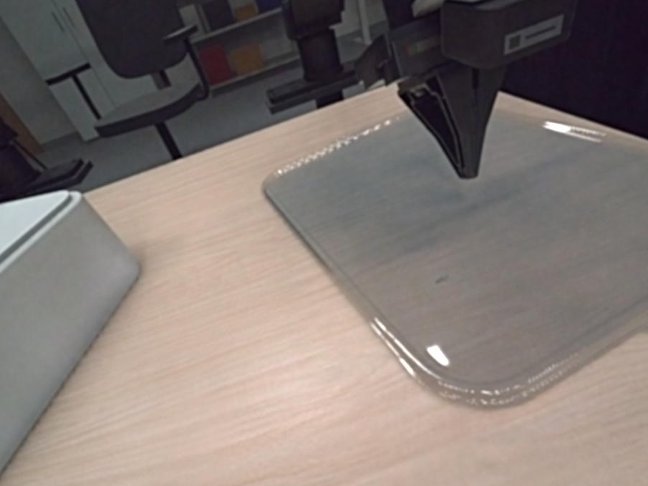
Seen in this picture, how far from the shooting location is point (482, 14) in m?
0.156

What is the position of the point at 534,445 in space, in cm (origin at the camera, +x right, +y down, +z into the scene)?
(8.0, 7.9, 13.8)

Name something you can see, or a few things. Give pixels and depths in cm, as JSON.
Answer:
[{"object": "clear plastic lid", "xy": [500, 321], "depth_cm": 17.8}]

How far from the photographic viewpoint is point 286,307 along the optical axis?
22.8 centimetres

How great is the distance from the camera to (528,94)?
5.731 feet

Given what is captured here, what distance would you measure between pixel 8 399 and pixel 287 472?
6.64 inches

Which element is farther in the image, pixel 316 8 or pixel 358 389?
pixel 316 8

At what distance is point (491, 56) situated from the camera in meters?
0.163

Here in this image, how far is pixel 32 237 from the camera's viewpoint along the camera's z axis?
0.225 m

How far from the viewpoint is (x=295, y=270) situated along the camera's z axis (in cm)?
25.6

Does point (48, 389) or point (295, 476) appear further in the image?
point (48, 389)

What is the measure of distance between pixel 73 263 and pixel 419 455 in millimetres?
251

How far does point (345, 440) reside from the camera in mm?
154

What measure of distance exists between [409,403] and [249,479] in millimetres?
79

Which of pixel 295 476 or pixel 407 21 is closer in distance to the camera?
pixel 295 476

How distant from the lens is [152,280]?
290 mm

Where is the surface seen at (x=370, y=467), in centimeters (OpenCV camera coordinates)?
(1.8, 9.3, 14.3)

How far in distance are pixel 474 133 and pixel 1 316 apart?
31.0 cm
